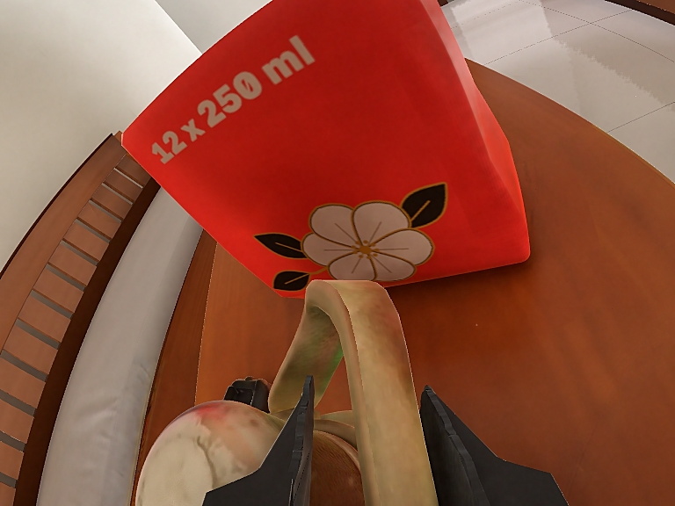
[request] Need depth of the point at 297,46 from the camera.
[reply] 15.6 cm
[request] Can you tell how far the point at 399,263 is from the camera?
[reply] 26.9 cm
[request] what is distance of the point at 315,81 to the camera
[reply] 17.1 cm
[request] The point at 445,168 is how far from the camera?
[reply] 19.9 cm
[request] how far away is the point at 315,431 from the camera in this shot
[reply] 12.0 cm
[request] How far does the camera sit from the point at 257,146?
[reply] 20.9 cm
[request] Can you tell how far the point at 332,266 is from the camera?
[reply] 28.8 cm
[request] Distance of the point at 315,431 relative to the point at 257,146?
[reply] 16.8 cm
